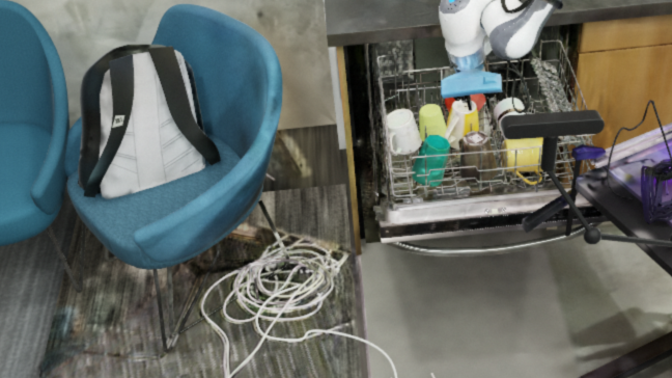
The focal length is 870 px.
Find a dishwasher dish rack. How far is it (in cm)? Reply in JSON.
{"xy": [387, 143], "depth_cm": 227.0}
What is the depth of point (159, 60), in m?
2.474
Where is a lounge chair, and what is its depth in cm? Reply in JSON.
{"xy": [233, 100], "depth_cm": 266.7}
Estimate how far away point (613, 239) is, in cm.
169.8
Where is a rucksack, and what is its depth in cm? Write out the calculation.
Location: (155, 113)
Opposite edges: (110, 49), (154, 186)
Apparent size = sqrt((154 - 110)^2 + (186 - 49)^2) = 144 px
Physical size: about 41.4 cm
Depth = focal length * physical size / apparent size = 870 * 41.4 / 144 = 250.1 cm
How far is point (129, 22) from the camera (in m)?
3.126
